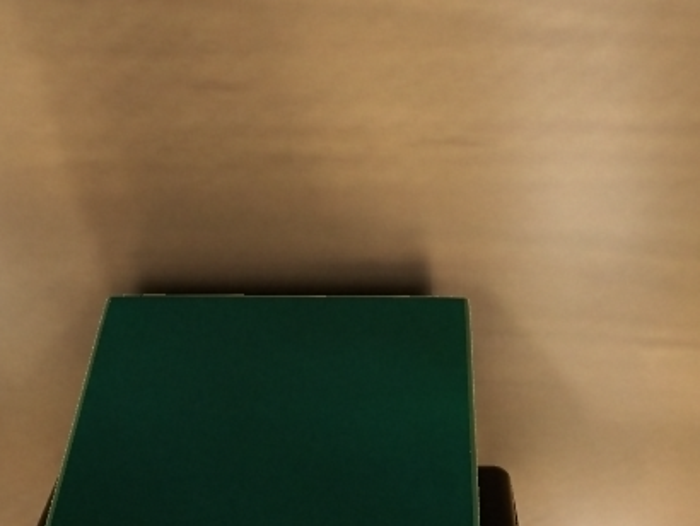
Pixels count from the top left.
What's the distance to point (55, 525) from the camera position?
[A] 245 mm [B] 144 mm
B
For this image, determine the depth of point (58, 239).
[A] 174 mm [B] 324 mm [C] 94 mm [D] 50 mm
A
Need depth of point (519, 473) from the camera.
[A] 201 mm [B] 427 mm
A
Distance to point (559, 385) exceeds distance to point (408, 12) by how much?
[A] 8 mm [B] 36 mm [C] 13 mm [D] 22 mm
B
